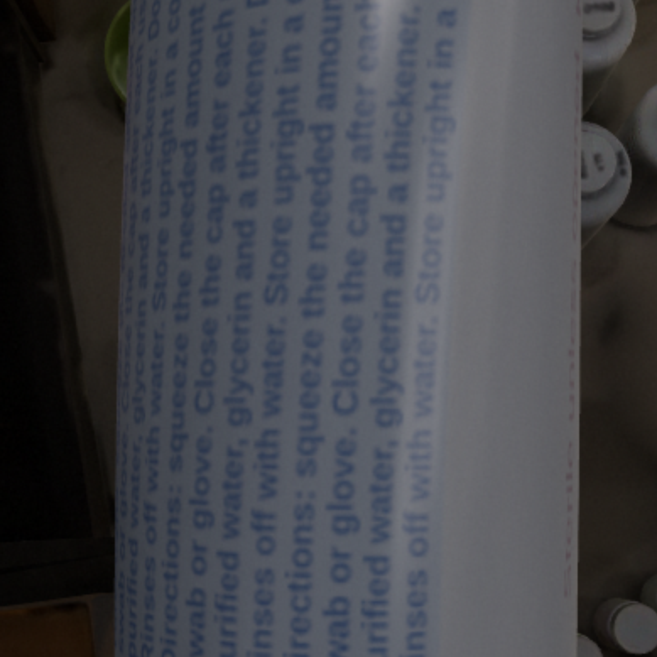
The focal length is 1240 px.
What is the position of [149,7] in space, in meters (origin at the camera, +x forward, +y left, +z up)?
(0.097, 0.014, 0.025)

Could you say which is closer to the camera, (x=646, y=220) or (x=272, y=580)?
(x=272, y=580)

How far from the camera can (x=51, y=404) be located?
42.07 inches

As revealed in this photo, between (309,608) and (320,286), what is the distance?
22 millimetres

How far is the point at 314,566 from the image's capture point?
0.272 ft

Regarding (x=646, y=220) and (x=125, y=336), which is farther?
(x=646, y=220)

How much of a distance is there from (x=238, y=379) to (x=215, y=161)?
0.052 ft

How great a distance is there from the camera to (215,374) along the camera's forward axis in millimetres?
87

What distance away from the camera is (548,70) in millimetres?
88

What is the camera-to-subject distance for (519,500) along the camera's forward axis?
0.09m

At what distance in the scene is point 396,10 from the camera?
0.278 feet

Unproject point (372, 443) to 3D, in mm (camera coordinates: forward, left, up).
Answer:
(83, -3, -8)

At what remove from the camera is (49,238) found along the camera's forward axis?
110.3 centimetres

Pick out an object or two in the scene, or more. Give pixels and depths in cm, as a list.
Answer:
- white tube (412, 71): 8.4 cm

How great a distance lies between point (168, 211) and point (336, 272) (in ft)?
0.05

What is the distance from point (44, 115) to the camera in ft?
4.05

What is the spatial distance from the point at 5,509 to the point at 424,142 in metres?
1.03

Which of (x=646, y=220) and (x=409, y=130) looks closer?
(x=409, y=130)
